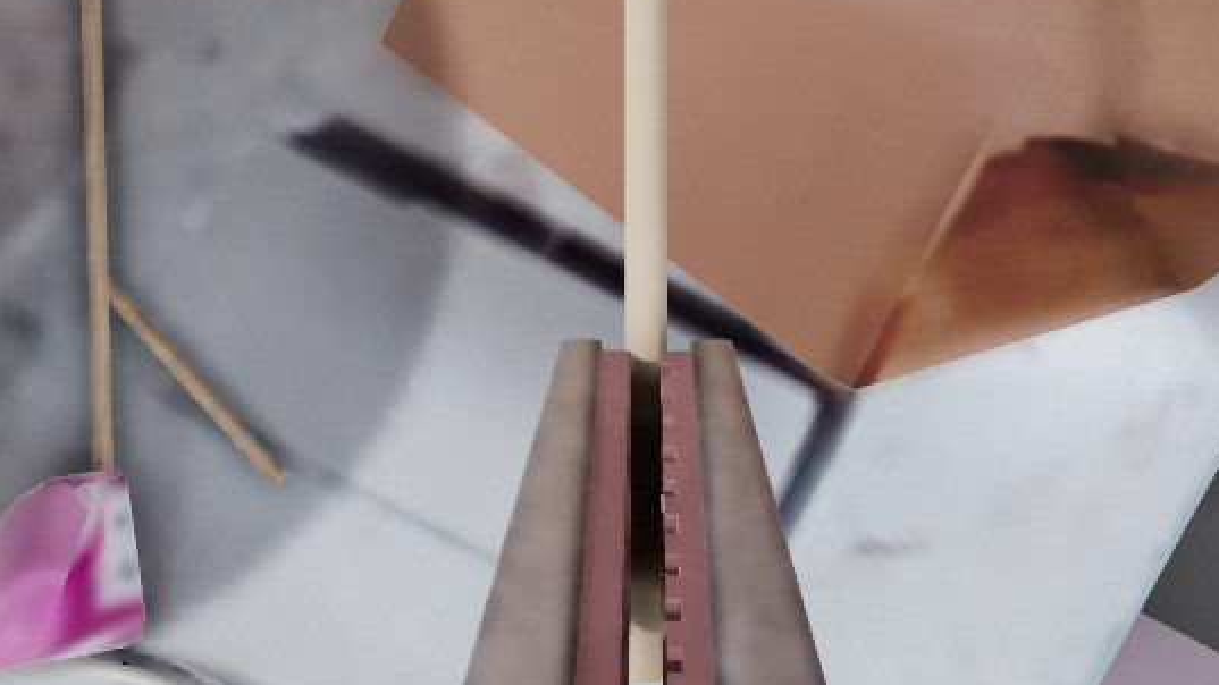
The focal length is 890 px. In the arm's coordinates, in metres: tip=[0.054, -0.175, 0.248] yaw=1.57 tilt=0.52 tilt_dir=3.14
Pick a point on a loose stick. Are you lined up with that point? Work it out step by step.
Loose stick: at (103, 402)
Going straight down, the gripper lands at: (647, 334)
Offset right in the image ≈ -0.143 m
Offset up in the image ≈ -0.017 m
Image right, in the arm's axes = (cos(yaw), sin(yaw)) = (cos(1.57), sin(1.57)) = (0.001, 1.000)
Image up, in the arm's axes = (-sin(yaw), cos(yaw)) = (-1.000, 0.001)
Move = offset right · image right + offset up · image up = -0.143 · (0.001, 1.000) + (-0.017) · (-1.000, 0.001) = (0.017, -0.143) m
Target = tip + move = (0.054, -0.175) + (0.017, -0.143) = (0.071, -0.318) m
Length of the move = √(0.017² + (-0.143)²) = 0.144 m
Lined up (within 0.02 m)? 0.144 ≥ 0.02, so no
